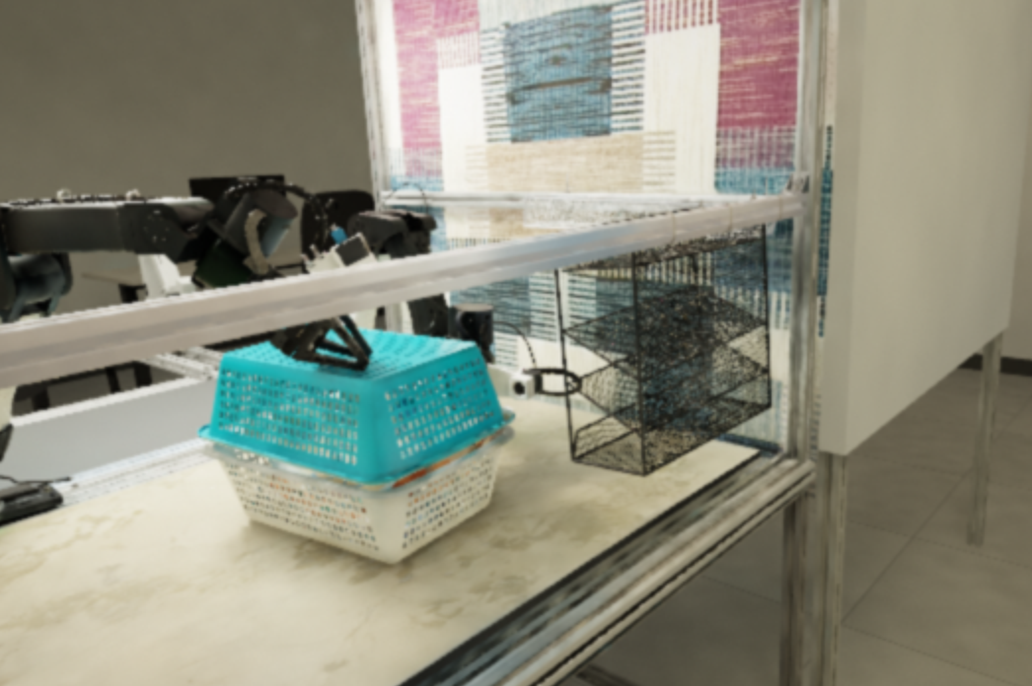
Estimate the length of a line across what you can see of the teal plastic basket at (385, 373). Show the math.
True size ≈ 37.3 cm
Opposite edges: (215, 387), (508, 424)
Size in the image = √((508 − 215)² + (424 − 387)²) = 295 px
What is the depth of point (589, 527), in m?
0.981
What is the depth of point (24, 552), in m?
0.982
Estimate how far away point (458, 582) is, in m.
0.864
